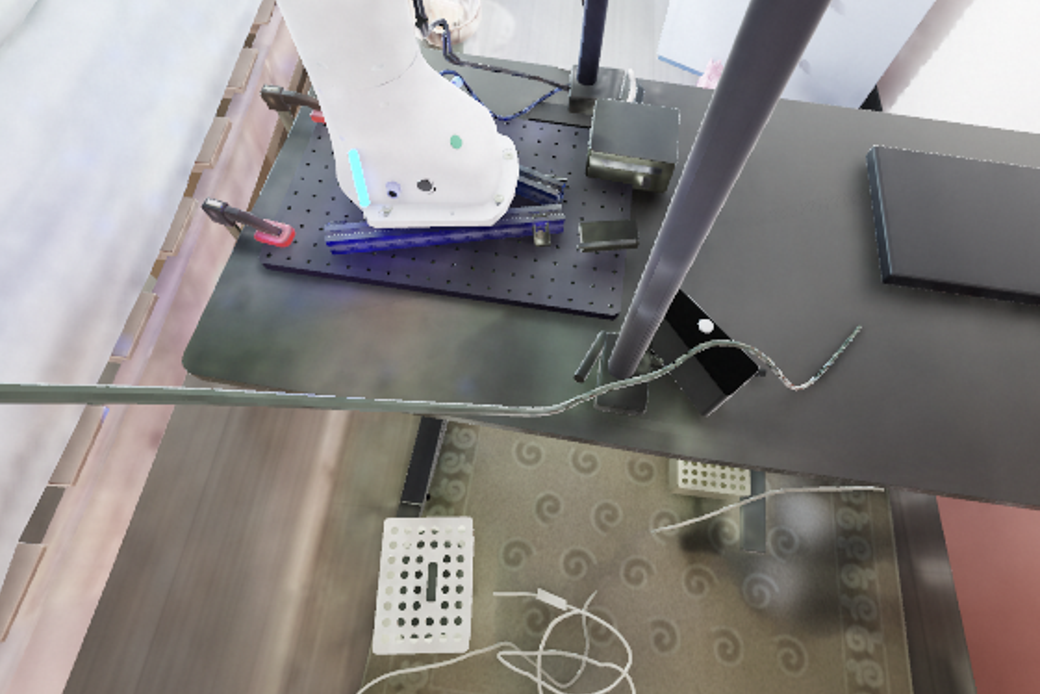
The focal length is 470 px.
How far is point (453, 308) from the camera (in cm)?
58.8
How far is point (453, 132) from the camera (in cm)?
50.4
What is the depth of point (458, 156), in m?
0.51
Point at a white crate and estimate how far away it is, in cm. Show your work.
Location: (421, 611)
Opposite edges: (378, 585), (472, 587)
Size in the image = √((472 - 378)² + (587 - 585)²) = 94 px
Actual size ≈ 22.5 cm
Distance = focal length × actual size / size in the image = 470 × 22.5 / 94 = 112.5 cm
